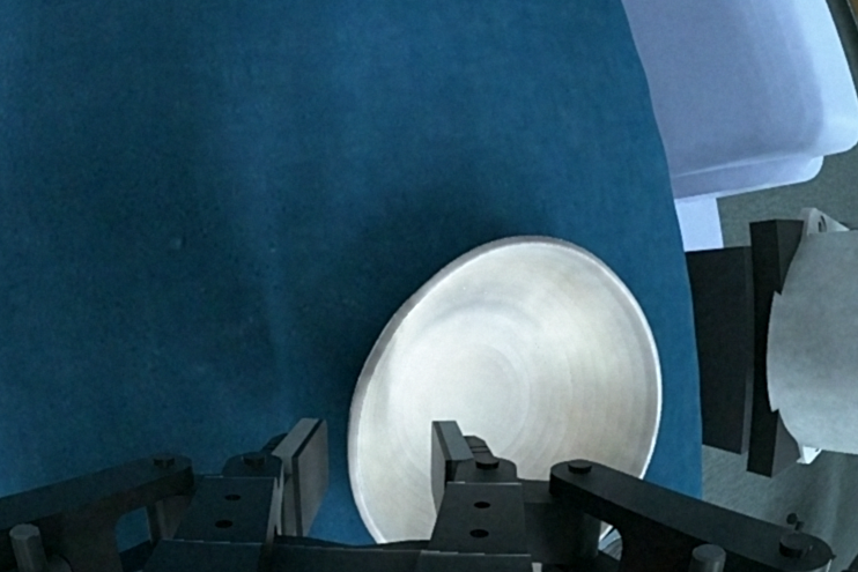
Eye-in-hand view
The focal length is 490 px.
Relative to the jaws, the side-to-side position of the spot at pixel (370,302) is 0.5 cm to the left.
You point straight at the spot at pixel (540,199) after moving 6.8 cm to the right and 8.8 cm up.
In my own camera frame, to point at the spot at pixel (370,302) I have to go up.
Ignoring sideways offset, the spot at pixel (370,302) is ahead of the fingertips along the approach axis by 5.2 cm.
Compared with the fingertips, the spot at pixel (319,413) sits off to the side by 2.4 cm to the left.
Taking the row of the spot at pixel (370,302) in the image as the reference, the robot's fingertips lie below it.
